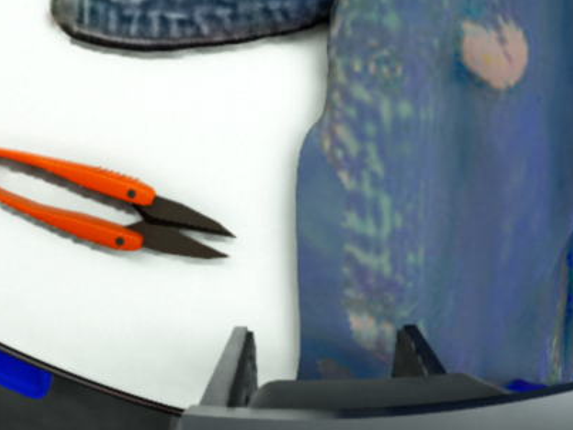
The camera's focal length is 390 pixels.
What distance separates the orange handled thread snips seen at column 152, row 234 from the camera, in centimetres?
12.6 centimetres
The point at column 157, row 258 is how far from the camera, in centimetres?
13.4 centimetres
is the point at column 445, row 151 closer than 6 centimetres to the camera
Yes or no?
no
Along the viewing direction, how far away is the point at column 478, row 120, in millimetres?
119 millimetres
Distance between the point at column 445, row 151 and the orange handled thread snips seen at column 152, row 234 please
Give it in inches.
4.1 inches
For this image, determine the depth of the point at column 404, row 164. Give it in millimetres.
123 millimetres
